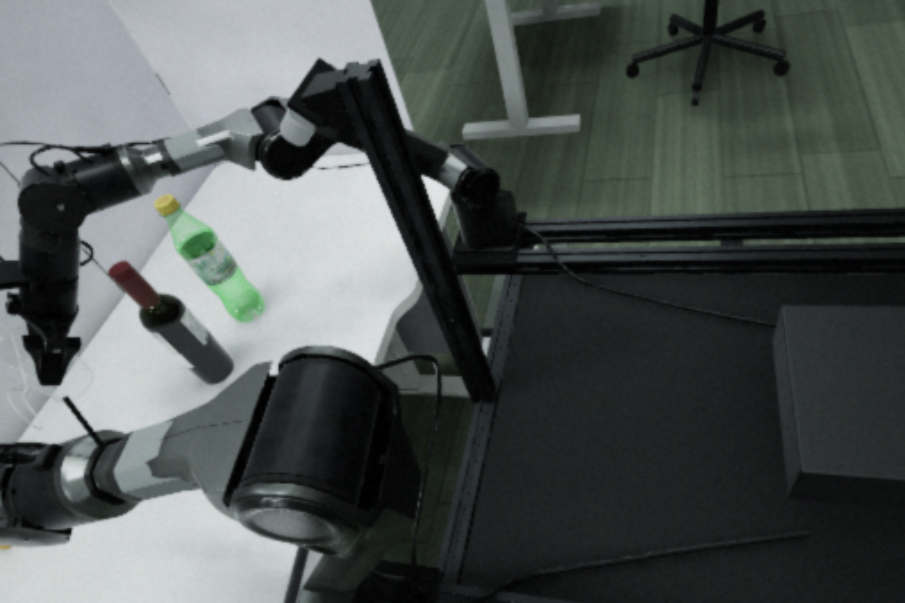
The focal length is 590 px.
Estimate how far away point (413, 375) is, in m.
1.745
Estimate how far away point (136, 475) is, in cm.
33.8
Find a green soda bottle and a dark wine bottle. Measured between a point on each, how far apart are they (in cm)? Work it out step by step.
Green soda bottle: pixel (236, 293), depth ~ 97.0 cm
Dark wine bottle: pixel (168, 307), depth ~ 83.2 cm
Gap across the image ~ 4.9 cm
Depth gap = 97.0 - 83.2 = 13.8 cm
Distance = sqrt(gap across the image**2 + depth gap**2) = sqrt(4.9**2 + 13.8**2) = 14.6 cm
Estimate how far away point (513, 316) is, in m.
0.928
